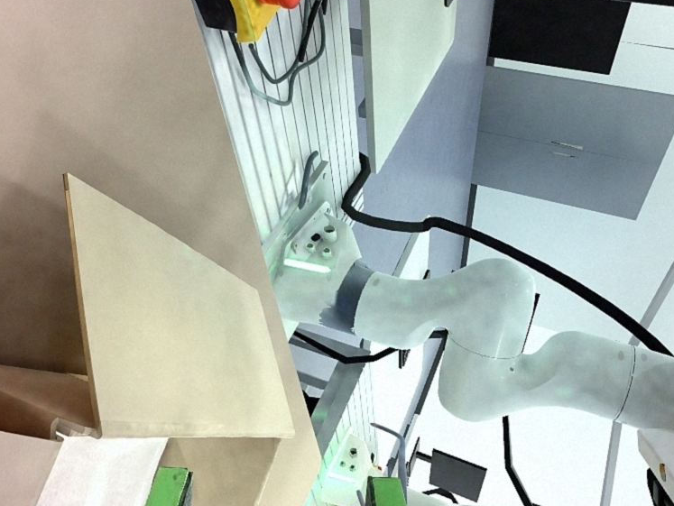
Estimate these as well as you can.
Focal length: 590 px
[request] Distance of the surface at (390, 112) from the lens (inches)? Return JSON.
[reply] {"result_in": 52.3}
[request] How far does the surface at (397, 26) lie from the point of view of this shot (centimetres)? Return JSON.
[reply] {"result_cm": 121.9}
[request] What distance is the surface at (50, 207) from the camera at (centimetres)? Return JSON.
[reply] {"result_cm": 31.6}
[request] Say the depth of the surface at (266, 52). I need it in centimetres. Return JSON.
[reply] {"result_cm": 75.8}
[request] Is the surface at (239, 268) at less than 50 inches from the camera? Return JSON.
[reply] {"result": true}
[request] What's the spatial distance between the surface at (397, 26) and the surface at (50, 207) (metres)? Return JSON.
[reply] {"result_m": 1.045}
